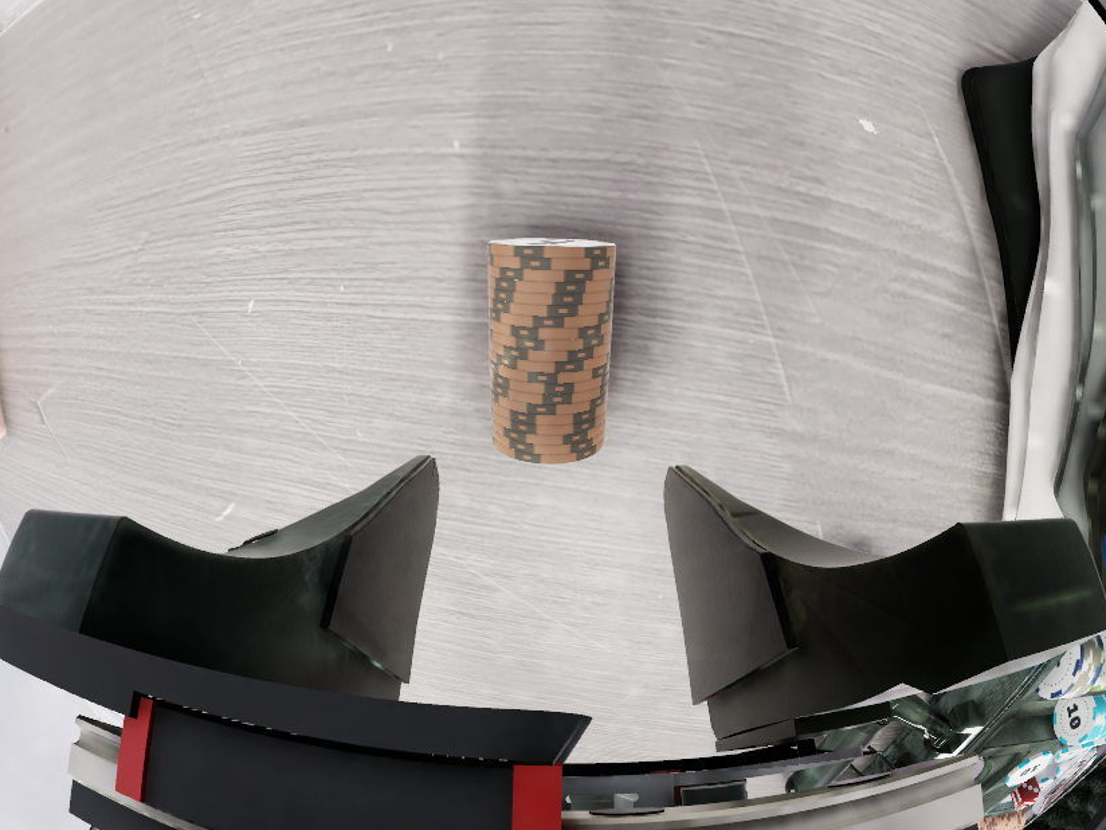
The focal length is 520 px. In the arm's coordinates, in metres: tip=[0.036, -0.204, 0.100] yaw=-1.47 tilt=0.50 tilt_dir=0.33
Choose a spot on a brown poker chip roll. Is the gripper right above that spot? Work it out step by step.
Brown poker chip roll: at (568, 335)
Spot straight below the gripper: (563, 429)
Offset right in the image ≈ 0.002 m
Offset up in the image ≈ 0.030 m
Image right, in the arm's axes = (cos(yaw), sin(yaw)) = (cos(-1.47), sin(-1.47)) = (0.101, -0.995)
Image up, in the arm's axes = (-sin(yaw), cos(yaw)) = (0.995, 0.101)
Move = offset right × image right + offset up × image up = 0.002 × (0.101, -0.995) + 0.030 × (0.995, 0.101) = (0.030, 0.001) m
Target = tip + move = (0.036, -0.204) + (0.030, 0.001) = (0.066, -0.203) m
Length of the move = √(0.030² + 0.001²) = 0.030 m
Lined up (within 0.02 m)? 0.030 ≥ 0.02, so no
